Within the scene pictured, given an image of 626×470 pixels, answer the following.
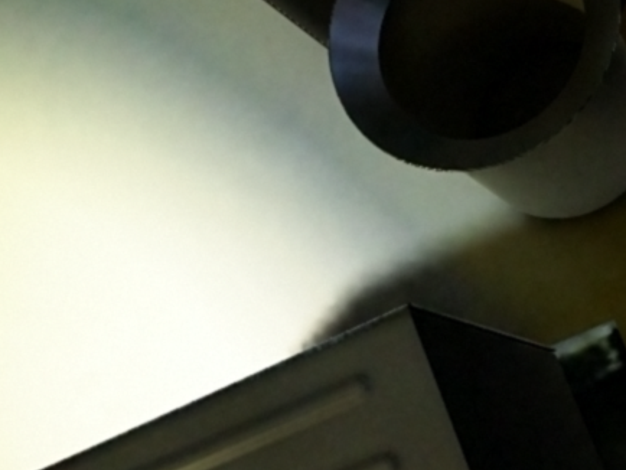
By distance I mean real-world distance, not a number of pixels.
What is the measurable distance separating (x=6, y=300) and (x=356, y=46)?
0.39 meters

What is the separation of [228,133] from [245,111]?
0.02 m

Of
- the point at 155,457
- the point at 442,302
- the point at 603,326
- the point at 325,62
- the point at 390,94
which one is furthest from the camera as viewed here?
the point at 325,62

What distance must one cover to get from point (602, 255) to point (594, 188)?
5.2cm

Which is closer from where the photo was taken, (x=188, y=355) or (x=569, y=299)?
(x=569, y=299)

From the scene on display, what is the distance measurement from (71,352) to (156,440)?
1.168 feet

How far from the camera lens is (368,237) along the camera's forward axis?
678 mm

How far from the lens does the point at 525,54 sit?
25.35 inches

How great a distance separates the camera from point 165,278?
73.7cm

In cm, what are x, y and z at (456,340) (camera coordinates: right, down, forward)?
(5.5, 4.1, 42.5)

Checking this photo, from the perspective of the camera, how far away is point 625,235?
61.2 cm

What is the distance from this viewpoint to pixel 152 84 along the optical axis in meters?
0.77

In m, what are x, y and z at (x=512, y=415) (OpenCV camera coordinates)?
(0.081, 0.073, 0.450)

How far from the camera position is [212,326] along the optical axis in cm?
71.5

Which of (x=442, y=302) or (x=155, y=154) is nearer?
(x=442, y=302)

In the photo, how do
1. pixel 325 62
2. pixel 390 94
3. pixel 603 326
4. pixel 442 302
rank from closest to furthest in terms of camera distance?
pixel 390 94, pixel 603 326, pixel 442 302, pixel 325 62

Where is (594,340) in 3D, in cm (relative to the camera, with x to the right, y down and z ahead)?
(15.4, 5.8, 60.7)

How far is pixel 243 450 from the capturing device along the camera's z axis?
403 mm

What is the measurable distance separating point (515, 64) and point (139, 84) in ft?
0.89

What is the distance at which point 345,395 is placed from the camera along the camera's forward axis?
0.39m

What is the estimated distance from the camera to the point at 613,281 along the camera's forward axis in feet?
2.00

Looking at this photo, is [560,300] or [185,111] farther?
[185,111]

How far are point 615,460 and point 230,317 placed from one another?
0.25m
